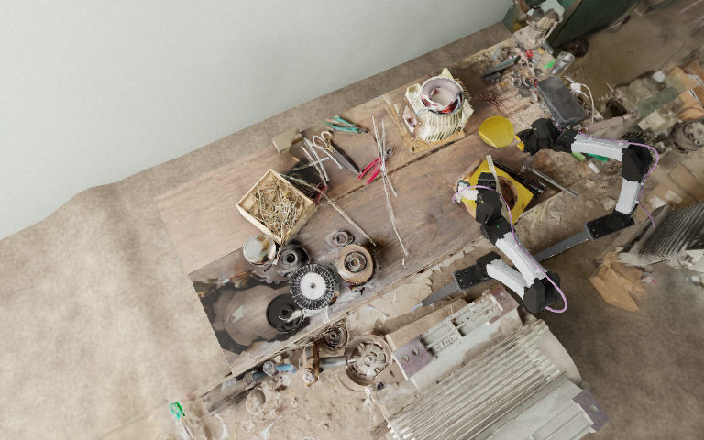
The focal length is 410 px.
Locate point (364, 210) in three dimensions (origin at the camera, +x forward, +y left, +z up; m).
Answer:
(1.712, -0.051, 0.040)

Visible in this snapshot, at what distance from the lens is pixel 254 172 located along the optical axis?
173.2 cm

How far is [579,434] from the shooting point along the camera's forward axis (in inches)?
62.24

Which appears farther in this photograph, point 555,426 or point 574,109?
point 574,109

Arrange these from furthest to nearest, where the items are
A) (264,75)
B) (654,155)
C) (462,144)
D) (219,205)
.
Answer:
(654,155) > (264,75) > (462,144) > (219,205)

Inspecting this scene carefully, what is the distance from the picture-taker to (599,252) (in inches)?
109.07

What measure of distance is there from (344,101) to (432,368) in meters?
1.972

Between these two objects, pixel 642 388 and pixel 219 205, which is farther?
pixel 642 388

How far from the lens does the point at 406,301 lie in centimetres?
253.9

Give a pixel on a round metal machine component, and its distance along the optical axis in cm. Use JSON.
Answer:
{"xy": [361, 268], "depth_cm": 152.5}

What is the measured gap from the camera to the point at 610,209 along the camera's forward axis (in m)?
2.873

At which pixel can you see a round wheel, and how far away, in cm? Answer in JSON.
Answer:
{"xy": [317, 293], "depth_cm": 147.5}

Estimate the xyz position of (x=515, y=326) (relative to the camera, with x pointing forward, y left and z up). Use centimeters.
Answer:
(183.6, -72.6, -47.4)

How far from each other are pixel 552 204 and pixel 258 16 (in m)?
2.205

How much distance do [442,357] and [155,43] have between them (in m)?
1.894

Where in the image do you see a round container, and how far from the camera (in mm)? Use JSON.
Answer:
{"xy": [256, 247], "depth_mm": 1544}

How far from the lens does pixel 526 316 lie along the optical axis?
1.875 meters

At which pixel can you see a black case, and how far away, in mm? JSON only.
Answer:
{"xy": [563, 99], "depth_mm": 1861}

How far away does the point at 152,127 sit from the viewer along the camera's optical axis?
2373 millimetres

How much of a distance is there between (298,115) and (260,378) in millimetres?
1729

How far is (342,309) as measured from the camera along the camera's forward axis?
5.182 feet
